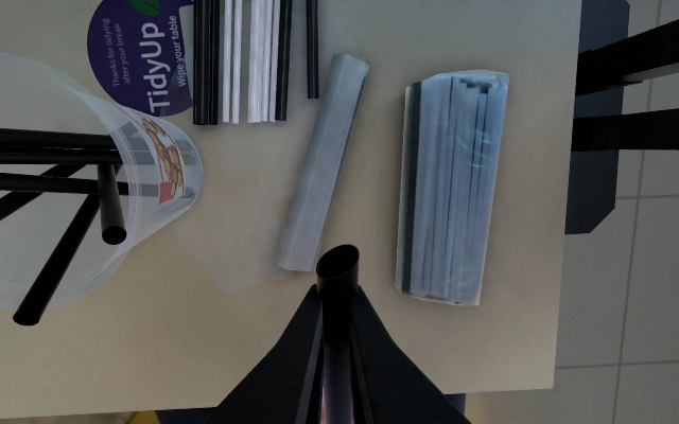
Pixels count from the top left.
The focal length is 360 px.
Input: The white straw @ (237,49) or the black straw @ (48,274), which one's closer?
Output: The black straw.
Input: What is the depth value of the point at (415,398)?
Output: 57 mm.
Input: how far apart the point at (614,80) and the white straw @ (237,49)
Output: 502 mm.
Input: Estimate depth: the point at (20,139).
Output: 228 mm.
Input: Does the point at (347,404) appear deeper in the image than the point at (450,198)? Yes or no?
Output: No.
